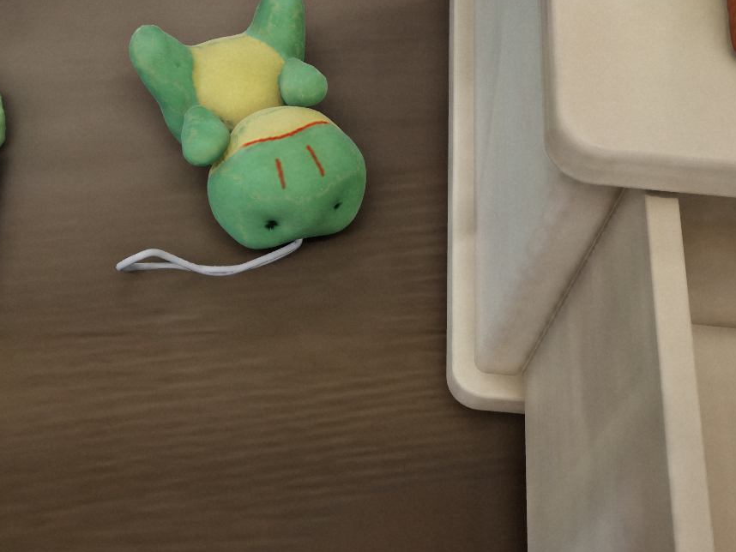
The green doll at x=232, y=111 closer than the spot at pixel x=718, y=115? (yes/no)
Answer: No.
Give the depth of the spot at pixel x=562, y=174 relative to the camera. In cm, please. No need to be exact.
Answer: Estimated at 19 cm.
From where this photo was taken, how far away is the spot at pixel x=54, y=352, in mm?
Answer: I'd estimate 261 mm.
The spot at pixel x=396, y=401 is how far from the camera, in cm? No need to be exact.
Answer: Maybe 26 cm.
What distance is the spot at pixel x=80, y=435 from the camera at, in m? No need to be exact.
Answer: It's roughly 0.25 m from the lens.
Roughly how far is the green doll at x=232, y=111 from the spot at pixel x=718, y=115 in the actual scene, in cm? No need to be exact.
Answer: About 13 cm, straight-line.
